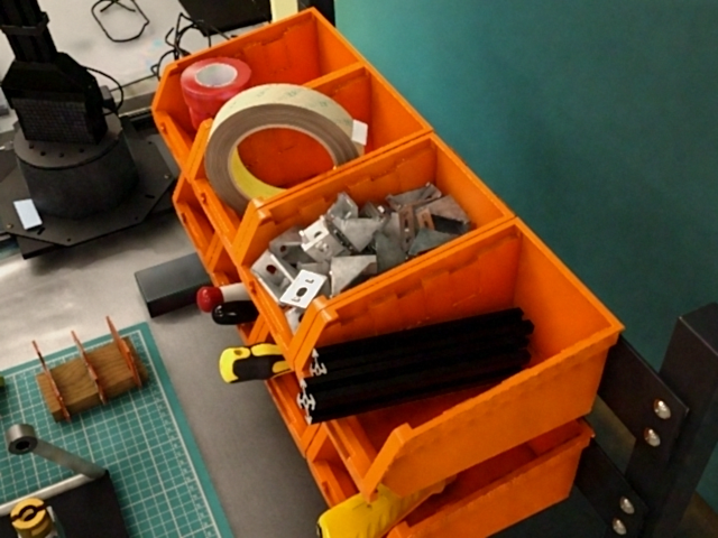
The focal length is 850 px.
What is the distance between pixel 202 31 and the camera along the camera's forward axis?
4.491 feet

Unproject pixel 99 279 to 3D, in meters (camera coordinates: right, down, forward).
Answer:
(-0.293, 0.012, 0.955)

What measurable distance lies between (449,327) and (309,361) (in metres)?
0.093

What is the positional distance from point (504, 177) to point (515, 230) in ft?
1.221

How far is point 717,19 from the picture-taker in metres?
0.568

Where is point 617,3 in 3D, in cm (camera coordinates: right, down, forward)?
(19.9, -20.5, 65.3)

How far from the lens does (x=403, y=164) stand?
1.956ft

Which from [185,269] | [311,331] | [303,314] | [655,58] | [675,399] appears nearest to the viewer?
[675,399]

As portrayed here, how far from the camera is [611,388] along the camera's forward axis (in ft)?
1.643

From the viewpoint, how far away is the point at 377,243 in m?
0.546

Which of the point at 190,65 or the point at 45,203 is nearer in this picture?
the point at 190,65

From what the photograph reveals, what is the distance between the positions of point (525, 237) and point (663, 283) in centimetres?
23.9

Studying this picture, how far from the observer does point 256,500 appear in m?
0.748

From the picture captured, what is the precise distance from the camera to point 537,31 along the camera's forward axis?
761 millimetres

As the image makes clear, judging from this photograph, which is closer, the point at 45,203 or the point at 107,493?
the point at 107,493

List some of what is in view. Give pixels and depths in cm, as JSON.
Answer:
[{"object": "orange bin", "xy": [405, 175], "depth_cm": 60.4}, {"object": "black aluminium profile", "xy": [406, 385], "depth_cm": 49.8}]

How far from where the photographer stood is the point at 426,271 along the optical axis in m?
0.520

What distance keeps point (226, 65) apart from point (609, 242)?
1.218 feet
